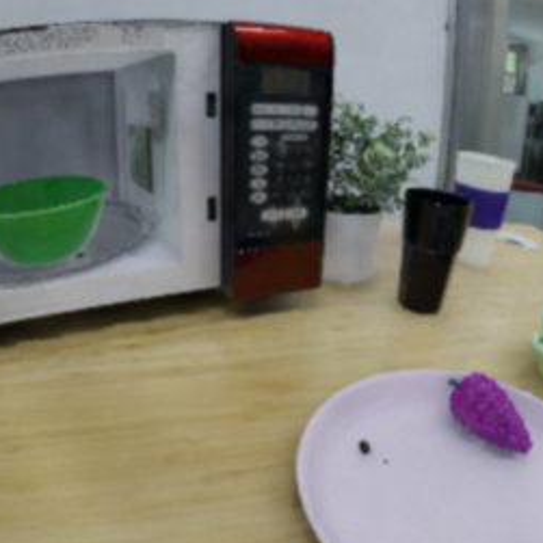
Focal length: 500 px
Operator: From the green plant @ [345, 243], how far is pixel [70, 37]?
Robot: ~14.5 in
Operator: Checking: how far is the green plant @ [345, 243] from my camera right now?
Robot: ~22.8 in
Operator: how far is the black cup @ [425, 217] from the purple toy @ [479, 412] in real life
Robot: ~8.8 in
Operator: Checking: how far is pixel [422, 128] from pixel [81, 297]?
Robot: ~28.8 in
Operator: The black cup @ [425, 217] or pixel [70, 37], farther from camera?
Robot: the black cup @ [425, 217]
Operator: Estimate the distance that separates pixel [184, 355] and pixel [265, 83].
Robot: ~10.1 in
